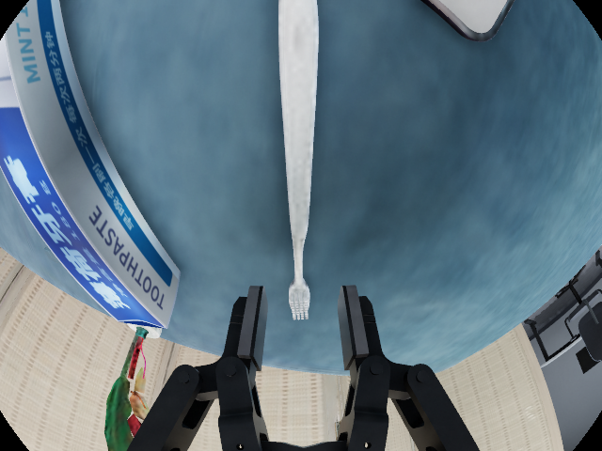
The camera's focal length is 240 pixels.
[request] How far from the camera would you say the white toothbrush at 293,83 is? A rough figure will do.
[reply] 3 in
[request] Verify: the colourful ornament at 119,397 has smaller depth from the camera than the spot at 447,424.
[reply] Nope
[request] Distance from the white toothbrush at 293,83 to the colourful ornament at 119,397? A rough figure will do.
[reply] 10 in
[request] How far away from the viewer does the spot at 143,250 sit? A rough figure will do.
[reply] 5 in
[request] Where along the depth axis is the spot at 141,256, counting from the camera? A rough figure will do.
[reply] 5 in
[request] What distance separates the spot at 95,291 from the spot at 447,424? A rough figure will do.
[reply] 7 in
